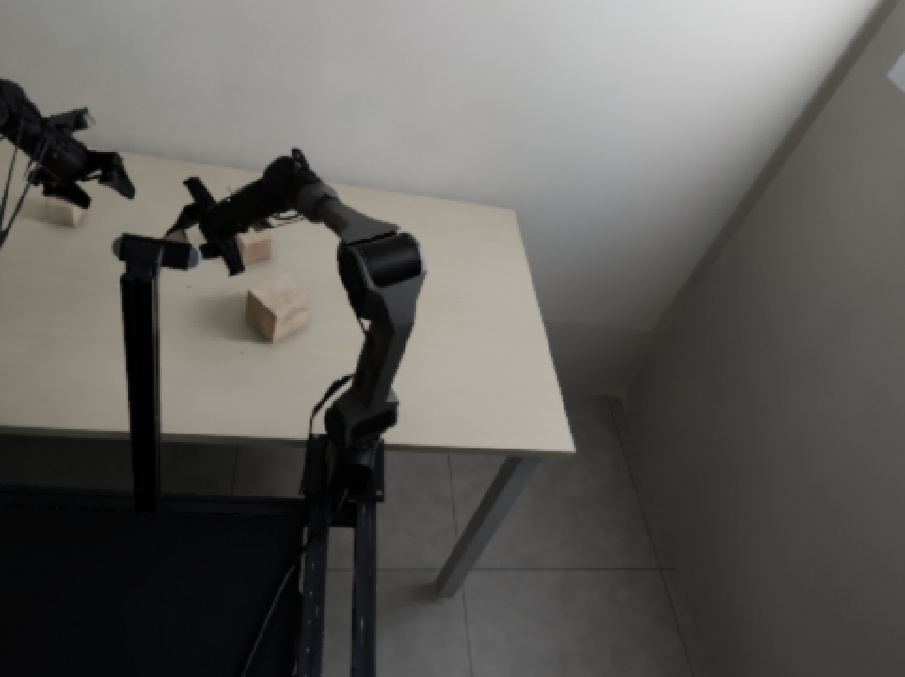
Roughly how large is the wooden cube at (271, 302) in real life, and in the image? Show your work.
Physical span: about 12.0 cm
Opposite edges: (254, 286), (300, 328)
Span in the image = sqrt((300 - 254)^2 + (328 - 286)^2) = 62 px
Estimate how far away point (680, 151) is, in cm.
174.3
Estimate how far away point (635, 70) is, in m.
1.568
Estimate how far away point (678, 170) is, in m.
1.784
